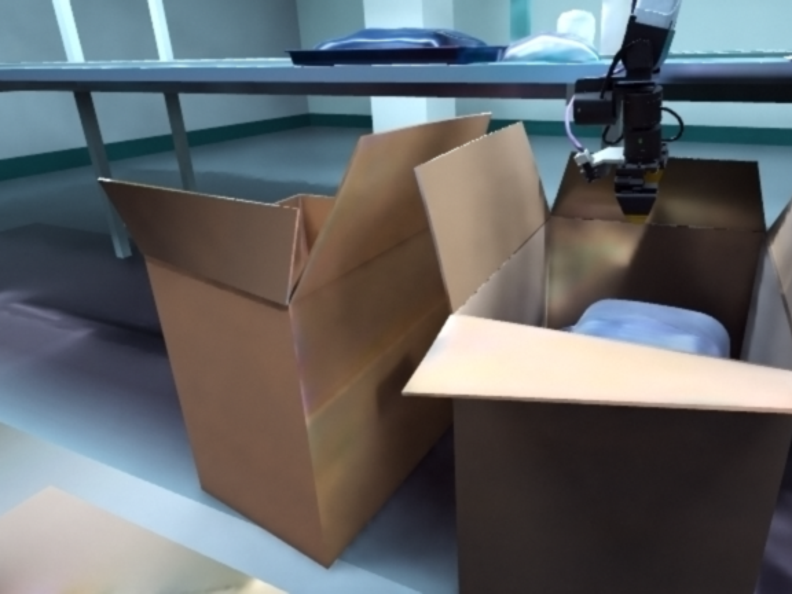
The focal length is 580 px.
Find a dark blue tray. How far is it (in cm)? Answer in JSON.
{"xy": [470, 55], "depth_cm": 116.8}
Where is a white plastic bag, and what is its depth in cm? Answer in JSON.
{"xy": [546, 48], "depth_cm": 123.2}
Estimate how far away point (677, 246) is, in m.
1.07
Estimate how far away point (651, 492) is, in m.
0.69
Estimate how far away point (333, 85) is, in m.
1.69
